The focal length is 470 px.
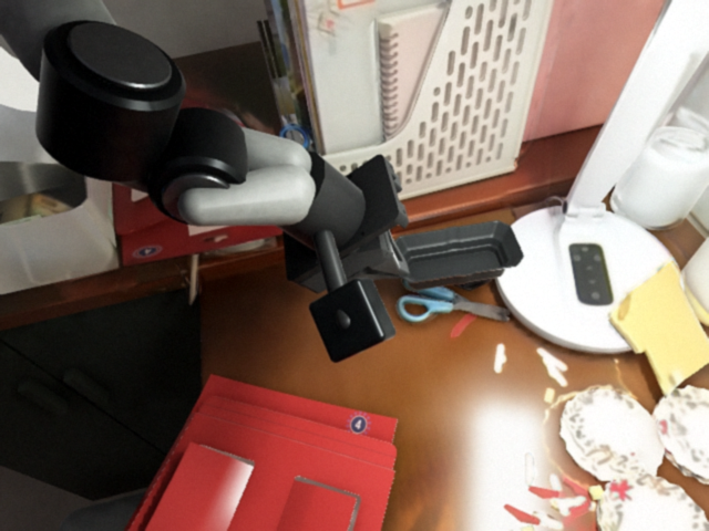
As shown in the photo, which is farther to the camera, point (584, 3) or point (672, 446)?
point (584, 3)

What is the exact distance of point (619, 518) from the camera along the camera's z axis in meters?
0.35

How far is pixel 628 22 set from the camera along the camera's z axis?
496 millimetres

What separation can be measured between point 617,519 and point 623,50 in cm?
47.3

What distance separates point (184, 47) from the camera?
87.3 cm

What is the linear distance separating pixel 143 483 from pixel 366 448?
875 mm

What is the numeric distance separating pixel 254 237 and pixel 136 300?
6.66 inches

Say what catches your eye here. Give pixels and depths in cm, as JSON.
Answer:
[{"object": "white desk lamp", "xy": [586, 287], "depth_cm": 44.2}, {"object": "black tray", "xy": [483, 251], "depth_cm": 44.2}, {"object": "white plastic file tray", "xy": [456, 17], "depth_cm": 39.5}]

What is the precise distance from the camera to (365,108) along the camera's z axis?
457 mm

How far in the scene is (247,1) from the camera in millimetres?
837

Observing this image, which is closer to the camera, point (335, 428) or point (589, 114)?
point (335, 428)

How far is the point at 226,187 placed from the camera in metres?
0.27

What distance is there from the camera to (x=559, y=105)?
0.56 meters

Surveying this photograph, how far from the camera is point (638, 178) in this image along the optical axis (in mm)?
479

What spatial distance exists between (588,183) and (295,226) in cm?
28.6

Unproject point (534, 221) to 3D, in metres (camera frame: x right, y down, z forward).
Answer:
(0.193, -0.047, 0.505)

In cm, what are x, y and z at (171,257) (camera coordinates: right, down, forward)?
(-19.4, -0.9, 49.9)

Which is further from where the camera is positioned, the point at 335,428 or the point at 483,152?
the point at 483,152
